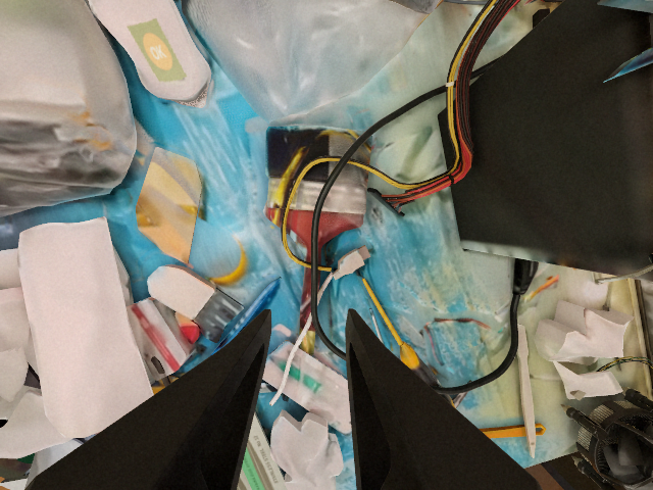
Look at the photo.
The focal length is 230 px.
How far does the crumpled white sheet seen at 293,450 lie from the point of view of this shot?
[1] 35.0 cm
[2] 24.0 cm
2
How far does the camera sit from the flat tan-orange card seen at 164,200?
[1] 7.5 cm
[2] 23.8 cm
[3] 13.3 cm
2
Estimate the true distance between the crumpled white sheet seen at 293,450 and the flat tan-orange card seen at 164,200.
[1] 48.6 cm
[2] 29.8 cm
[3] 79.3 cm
2
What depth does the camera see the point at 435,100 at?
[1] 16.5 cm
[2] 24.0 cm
2
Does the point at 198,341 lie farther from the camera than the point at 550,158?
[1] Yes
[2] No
1
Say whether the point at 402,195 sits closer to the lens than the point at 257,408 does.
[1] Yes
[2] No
1
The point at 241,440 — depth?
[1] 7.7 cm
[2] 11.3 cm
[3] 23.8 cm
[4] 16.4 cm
1
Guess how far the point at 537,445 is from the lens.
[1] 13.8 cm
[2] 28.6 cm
2
